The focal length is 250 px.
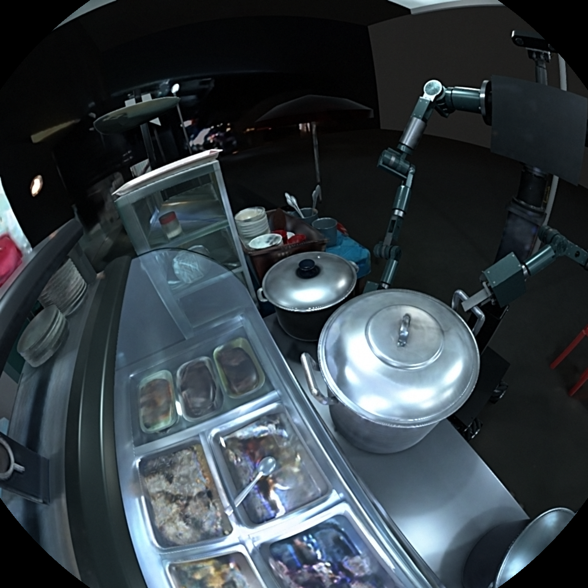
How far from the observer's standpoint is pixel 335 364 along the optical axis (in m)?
0.475

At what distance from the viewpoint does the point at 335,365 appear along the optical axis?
47.4cm

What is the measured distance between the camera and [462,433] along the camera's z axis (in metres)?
1.005

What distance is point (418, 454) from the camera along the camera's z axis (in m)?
0.532

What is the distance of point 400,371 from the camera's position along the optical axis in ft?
1.343

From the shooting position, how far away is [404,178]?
769mm

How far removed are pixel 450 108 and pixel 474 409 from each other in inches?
55.88

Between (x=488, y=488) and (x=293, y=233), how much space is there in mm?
1397

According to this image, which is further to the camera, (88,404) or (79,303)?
(79,303)

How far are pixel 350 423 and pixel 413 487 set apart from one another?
300 millimetres

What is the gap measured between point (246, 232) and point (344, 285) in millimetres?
567

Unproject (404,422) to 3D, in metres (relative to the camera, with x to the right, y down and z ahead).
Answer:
(0.197, 0.229, 0.369)

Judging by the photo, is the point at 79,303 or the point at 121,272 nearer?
the point at 79,303

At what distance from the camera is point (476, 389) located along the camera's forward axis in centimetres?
105.3

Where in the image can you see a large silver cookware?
(410, 373)

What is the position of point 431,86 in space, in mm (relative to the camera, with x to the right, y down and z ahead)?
(487, -735, 555)

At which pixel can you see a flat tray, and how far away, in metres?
(199,160), 0.664 metres

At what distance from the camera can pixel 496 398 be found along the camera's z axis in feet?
3.555

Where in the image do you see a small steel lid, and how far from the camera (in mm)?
(307, 290), 792 mm
